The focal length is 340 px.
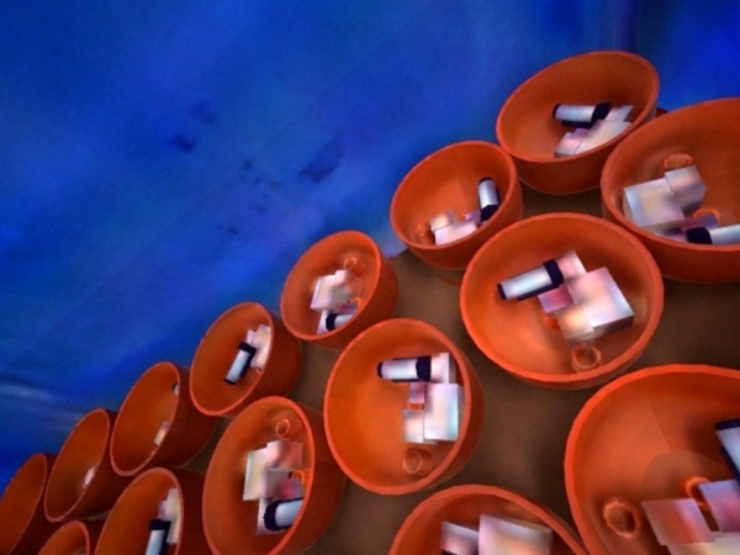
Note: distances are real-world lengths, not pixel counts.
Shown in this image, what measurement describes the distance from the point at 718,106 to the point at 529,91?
6.9cm

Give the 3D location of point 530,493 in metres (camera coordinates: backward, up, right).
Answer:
(-0.109, -0.072, 0.054)

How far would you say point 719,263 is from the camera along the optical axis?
0.283 ft

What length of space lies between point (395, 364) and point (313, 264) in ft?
0.241

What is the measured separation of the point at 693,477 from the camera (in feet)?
0.271

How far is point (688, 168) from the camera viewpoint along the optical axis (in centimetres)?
10.7

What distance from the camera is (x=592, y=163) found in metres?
0.120

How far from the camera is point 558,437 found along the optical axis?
112 millimetres

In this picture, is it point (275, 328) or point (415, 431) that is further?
point (275, 328)

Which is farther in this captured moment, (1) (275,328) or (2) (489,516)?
(1) (275,328)

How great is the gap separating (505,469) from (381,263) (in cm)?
9.0

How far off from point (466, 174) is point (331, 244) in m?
0.077

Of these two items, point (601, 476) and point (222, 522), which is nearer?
point (601, 476)

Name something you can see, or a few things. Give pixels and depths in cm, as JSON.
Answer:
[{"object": "round orange container", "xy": [459, 196], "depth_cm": 17.4}]

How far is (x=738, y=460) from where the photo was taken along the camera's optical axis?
0.248 ft

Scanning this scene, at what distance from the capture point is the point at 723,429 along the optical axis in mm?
79

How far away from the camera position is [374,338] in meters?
0.135

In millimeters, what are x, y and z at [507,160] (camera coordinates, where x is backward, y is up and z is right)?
(-133, 46, 56)
